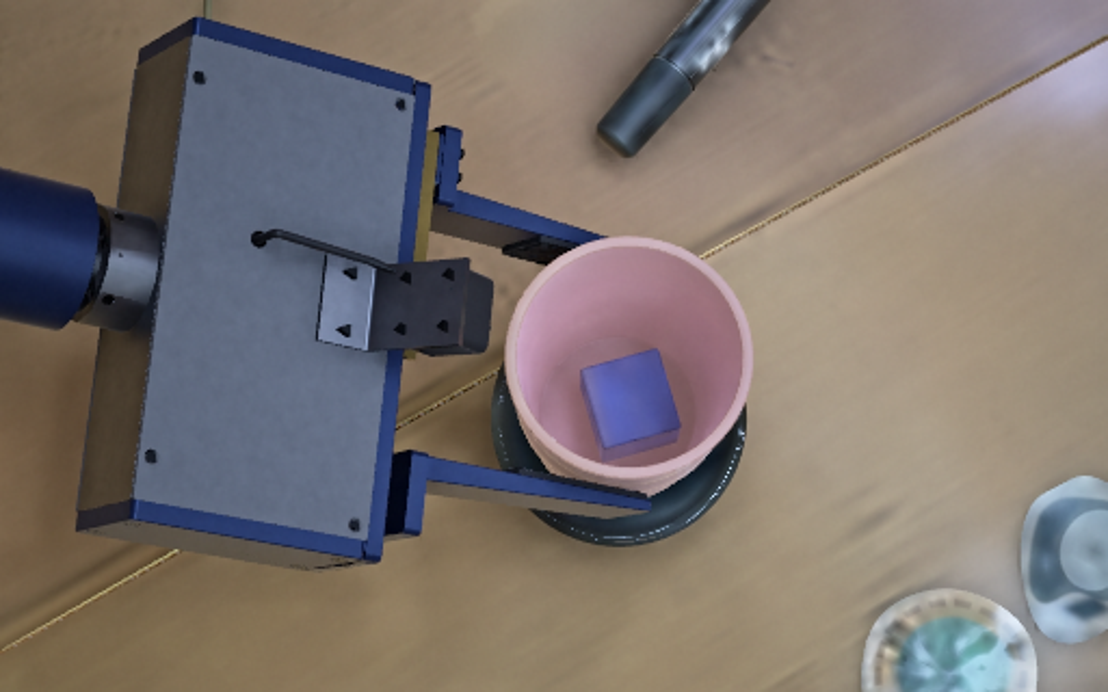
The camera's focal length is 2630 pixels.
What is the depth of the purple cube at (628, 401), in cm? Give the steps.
Real span ~ 3.5 cm
Opposite edges: (616, 359), (643, 451)
Span in the image = sqrt((643 - 616)**2 + (451 - 359)**2) = 96 px
Depth = focal length * real span / span in the image = 2630 * 3.5 / 96 = 95.9 cm
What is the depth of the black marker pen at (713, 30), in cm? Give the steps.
Real span ~ 2.0 cm
Opposite edges: (690, 10), (731, 45)
Span in the image = sqrt((731 - 690)**2 + (45 - 10)**2) = 54 px
Depth = focal length * real span / span in the image = 2630 * 2.0 / 54 = 97.4 cm
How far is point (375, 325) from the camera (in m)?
0.803
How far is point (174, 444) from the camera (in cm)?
76.6
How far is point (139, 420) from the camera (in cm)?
76.4
